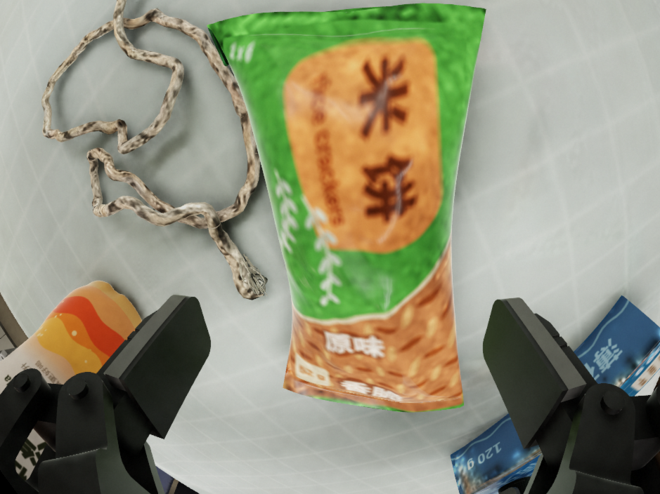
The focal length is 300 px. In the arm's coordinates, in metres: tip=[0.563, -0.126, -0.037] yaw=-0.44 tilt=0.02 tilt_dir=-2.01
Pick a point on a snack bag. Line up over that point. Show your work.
Snack bag: at (381, 281)
Where the gripper would land: (345, 288)
Gap right in the image ~ 0.013 m
Gap up in the image ~ 0.004 m
Image right, in the arm's axes = (cos(yaw), sin(yaw)) = (cos(-0.44), sin(-0.44)) = (0.905, -0.426)
Image up, in the arm's axes = (-sin(yaw), cos(yaw)) = (0.426, 0.905)
Move = gap right * image right + gap up * image up = 0.013 * (0.905, -0.426) + 0.004 * (0.426, 0.905) = (0.013, -0.002) m
Target = tip + move = (0.563, -0.126) + (0.013, -0.002) = (0.576, -0.128) m
Length of the move = sqrt(0.013**2 + (-0.002)**2) = 0.013 m
Lined up before moving (within 0.02 m)? 0.013 < 0.02, so yes
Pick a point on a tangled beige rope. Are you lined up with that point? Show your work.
Tangled beige rope: at (247, 281)
Where the gripper would land: (345, 288)
Gap right in the image ~ -0.052 m
Gap up in the image ~ -0.021 m, ignoring height (the point only appears above the landing spot because of the viewpoint)
Image right, in the arm's axes = (cos(yaw), sin(yaw)) = (cos(-0.44), sin(-0.44)) = (0.905, -0.426)
Image up, in the arm's axes = (-sin(yaw), cos(yaw)) = (0.426, 0.905)
Move = gap right * image right + gap up * image up = -0.052 * (0.905, -0.426) + (-0.021) * (0.426, 0.905) = (-0.056, 0.003) m
Target = tip + move = (0.563, -0.126) + (-0.056, 0.003) = (0.507, -0.123) m
Length of the move = sqrt((-0.056)**2 + 0.003**2) = 0.056 m
Lined up (within 0.02 m)? 0.056 >= 0.02, so no
